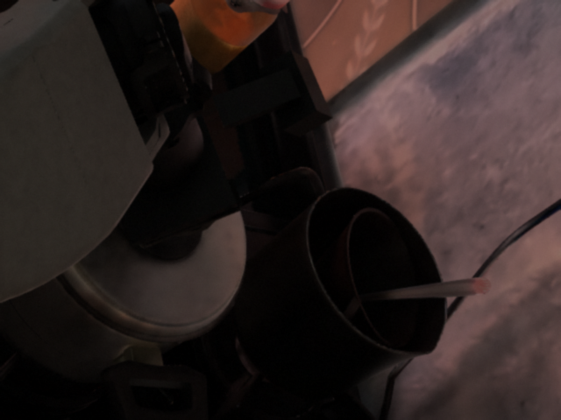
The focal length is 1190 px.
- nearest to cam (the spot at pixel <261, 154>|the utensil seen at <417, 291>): the utensil seen at <417, 291>
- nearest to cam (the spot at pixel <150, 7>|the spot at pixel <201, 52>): the spot at pixel <150, 7>
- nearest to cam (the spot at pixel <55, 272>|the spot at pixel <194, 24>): the spot at pixel <55, 272>
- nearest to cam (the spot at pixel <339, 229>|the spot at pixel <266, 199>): the spot at pixel <339, 229>
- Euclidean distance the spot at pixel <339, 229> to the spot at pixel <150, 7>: 494 millimeters
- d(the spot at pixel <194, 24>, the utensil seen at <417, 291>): 378 millimeters
